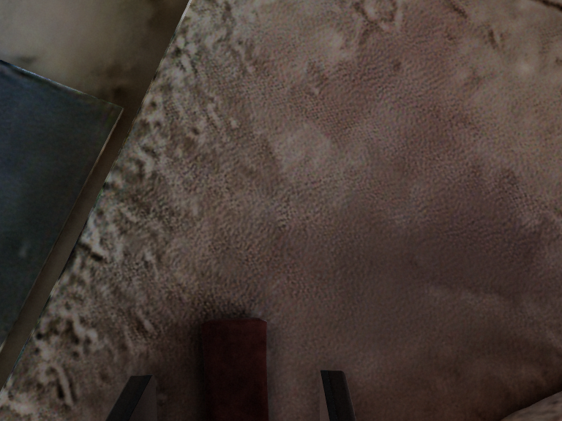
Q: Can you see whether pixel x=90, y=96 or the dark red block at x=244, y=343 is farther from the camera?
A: pixel x=90, y=96
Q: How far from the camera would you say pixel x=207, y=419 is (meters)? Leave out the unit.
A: 0.158
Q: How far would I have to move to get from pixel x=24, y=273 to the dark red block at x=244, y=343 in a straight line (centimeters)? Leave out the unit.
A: 9.0
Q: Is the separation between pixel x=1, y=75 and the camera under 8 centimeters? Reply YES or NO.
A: NO.
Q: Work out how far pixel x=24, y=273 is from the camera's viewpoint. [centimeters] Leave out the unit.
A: 19.2
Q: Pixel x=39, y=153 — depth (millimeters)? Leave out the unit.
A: 196
